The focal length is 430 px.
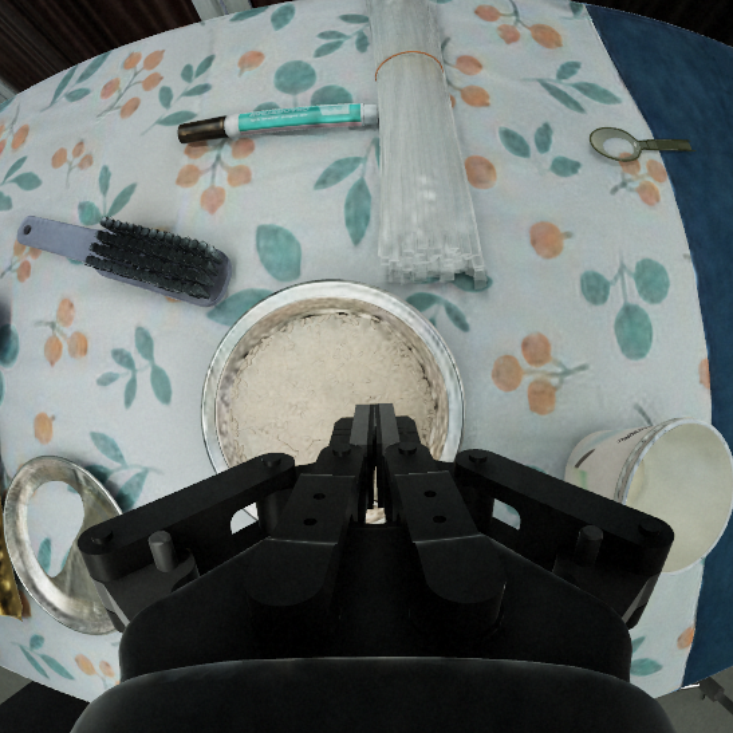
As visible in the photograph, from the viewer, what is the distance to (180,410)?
0.252m

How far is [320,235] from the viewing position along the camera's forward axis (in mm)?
256

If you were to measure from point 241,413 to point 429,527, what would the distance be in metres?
0.170

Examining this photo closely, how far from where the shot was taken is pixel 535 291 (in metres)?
0.247

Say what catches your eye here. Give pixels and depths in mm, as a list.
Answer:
- brush (188,278): 228 mm
- steel plate (67,591): 246 mm
- steel bowl (299,300): 215 mm

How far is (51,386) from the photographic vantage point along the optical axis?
25.7 centimetres

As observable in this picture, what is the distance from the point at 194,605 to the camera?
60mm

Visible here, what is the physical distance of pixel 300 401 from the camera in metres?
0.225

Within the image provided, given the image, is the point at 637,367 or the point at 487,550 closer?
the point at 487,550

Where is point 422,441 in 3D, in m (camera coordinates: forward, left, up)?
(0.220, -0.029, -0.039)

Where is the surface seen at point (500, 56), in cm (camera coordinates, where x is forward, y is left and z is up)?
(25.8, -10.3, 23.1)

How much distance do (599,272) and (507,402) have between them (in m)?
0.105

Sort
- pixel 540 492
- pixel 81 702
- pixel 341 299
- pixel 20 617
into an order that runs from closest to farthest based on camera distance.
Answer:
pixel 540 492 < pixel 341 299 < pixel 20 617 < pixel 81 702

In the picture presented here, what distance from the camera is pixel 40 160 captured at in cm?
27.3

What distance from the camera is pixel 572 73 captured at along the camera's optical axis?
0.254 metres

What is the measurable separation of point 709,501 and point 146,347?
1.111ft

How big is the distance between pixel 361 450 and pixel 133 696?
92 millimetres

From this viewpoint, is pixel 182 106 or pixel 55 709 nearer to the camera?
pixel 182 106
